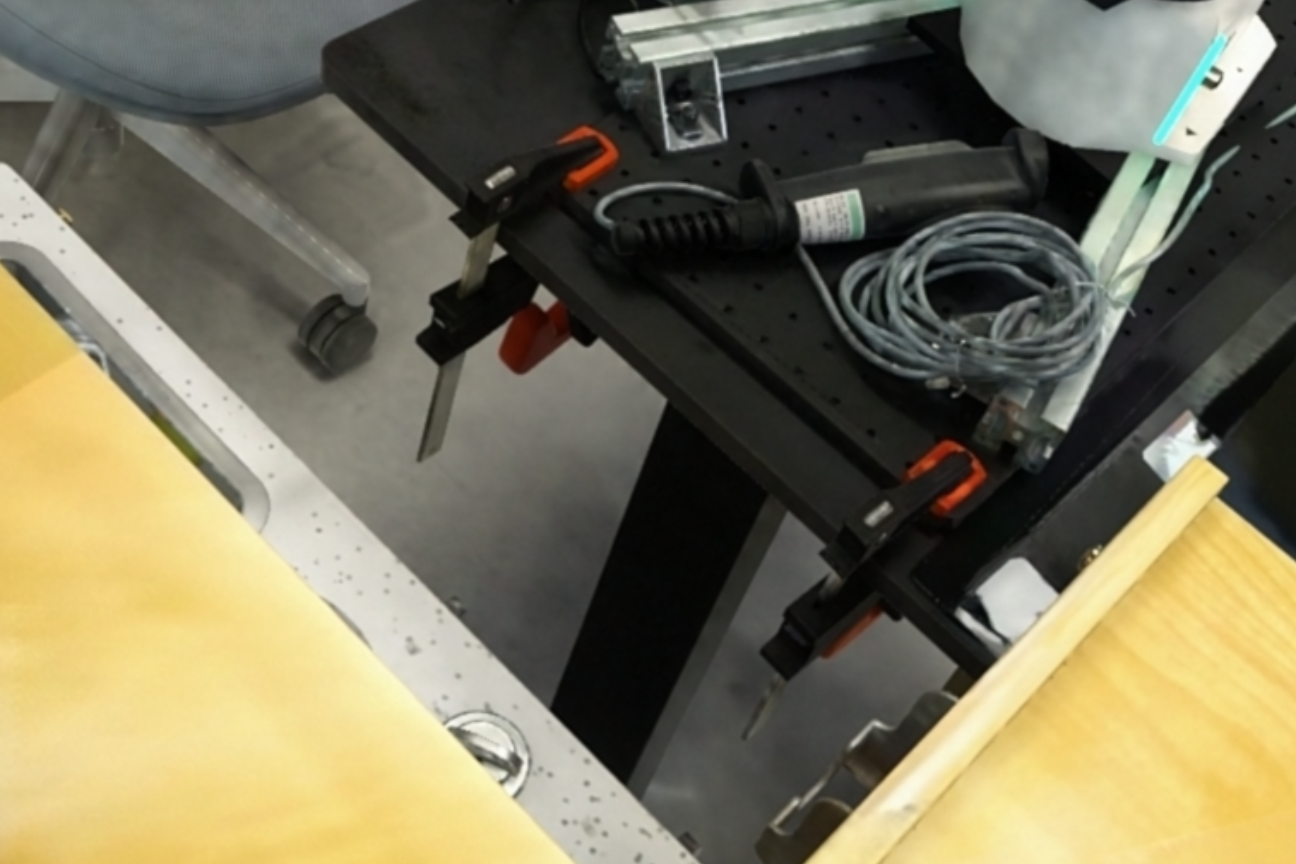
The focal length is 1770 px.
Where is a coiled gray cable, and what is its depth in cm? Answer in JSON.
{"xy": [1045, 254], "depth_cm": 91.6}
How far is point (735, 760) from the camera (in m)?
1.562
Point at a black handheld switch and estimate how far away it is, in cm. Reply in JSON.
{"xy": [862, 201], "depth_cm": 95.7}
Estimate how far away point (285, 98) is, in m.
1.342
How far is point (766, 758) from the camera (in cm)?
157.0
